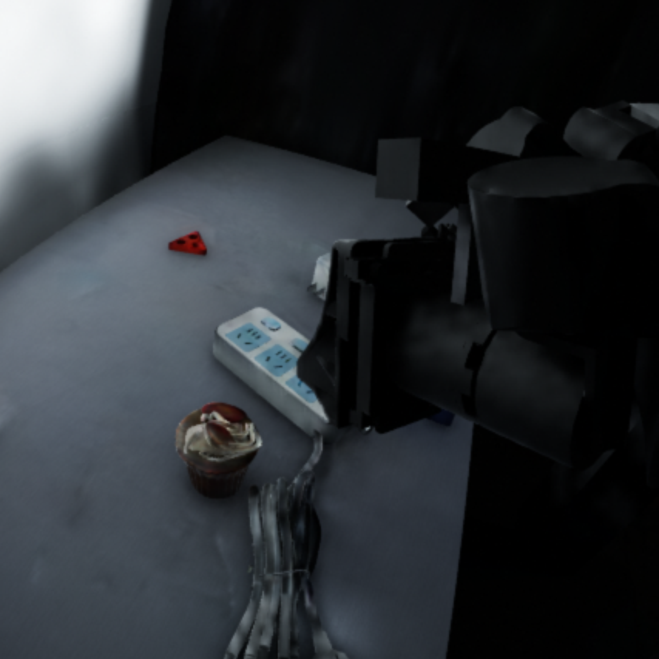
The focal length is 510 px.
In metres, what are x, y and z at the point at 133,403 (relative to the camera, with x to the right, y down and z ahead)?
(-0.184, 0.066, 0.447)

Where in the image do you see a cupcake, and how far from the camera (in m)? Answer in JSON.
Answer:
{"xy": [210, 462], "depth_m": 0.353}

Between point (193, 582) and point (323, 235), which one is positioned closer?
point (193, 582)

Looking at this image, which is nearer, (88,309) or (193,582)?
(193,582)

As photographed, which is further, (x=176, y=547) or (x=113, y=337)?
(x=113, y=337)

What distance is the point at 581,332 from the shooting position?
152 millimetres

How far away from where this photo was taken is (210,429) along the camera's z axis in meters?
0.358

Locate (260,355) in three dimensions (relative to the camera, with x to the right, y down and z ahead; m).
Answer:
(-0.066, 0.025, 0.483)

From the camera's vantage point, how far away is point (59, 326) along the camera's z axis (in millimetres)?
505

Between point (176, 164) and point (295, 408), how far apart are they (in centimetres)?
62.9

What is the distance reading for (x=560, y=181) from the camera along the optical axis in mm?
145

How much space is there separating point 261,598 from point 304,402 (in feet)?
0.599

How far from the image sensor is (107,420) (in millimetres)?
426

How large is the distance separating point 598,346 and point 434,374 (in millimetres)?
81

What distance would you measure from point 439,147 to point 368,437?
1.084 feet

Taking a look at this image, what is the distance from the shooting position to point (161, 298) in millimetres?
574

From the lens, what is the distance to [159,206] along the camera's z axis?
0.750 metres

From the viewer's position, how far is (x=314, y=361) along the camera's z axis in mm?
318
